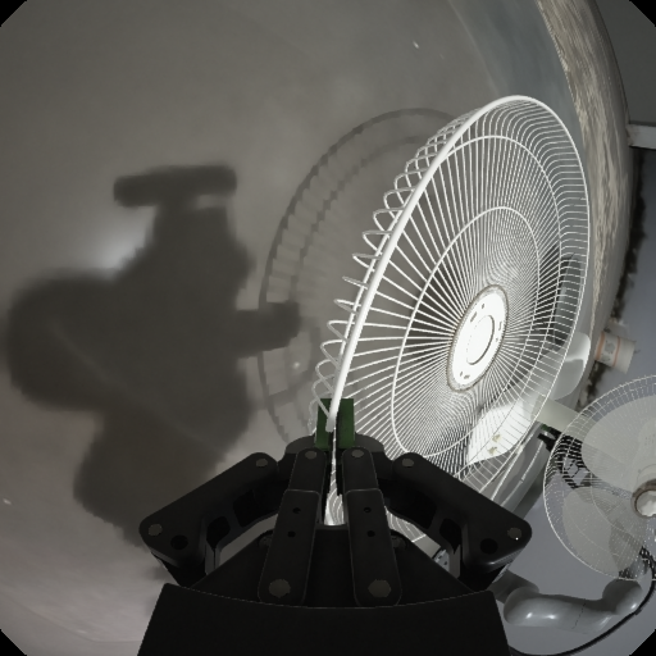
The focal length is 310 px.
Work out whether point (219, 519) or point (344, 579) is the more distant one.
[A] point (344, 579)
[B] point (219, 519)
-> [B]
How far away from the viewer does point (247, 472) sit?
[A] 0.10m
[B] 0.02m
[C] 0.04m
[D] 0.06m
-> [A]
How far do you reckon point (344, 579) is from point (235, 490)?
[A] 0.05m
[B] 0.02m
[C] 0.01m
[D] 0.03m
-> [A]
